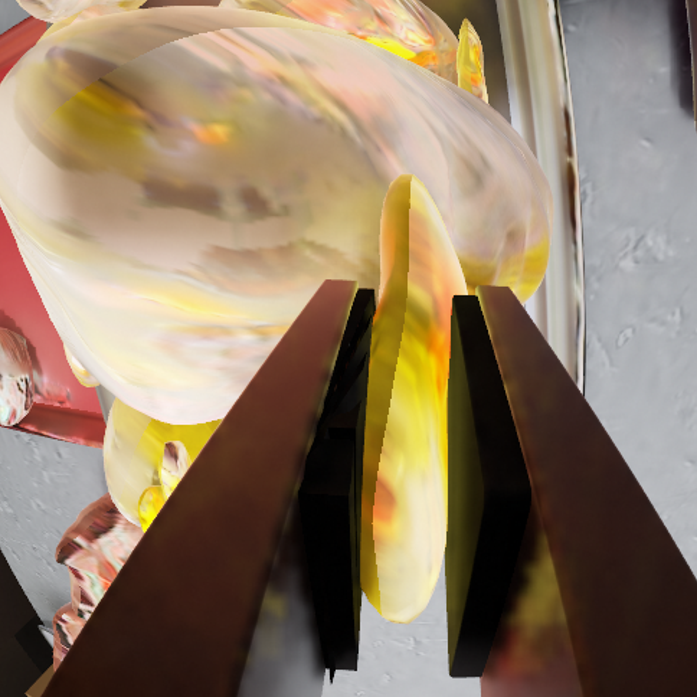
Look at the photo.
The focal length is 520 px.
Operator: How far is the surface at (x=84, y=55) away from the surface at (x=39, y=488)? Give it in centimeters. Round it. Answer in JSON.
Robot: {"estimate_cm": 67}
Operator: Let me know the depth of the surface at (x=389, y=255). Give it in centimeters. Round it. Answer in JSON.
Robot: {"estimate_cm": 6}
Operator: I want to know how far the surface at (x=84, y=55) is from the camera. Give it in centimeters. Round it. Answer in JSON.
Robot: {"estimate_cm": 7}
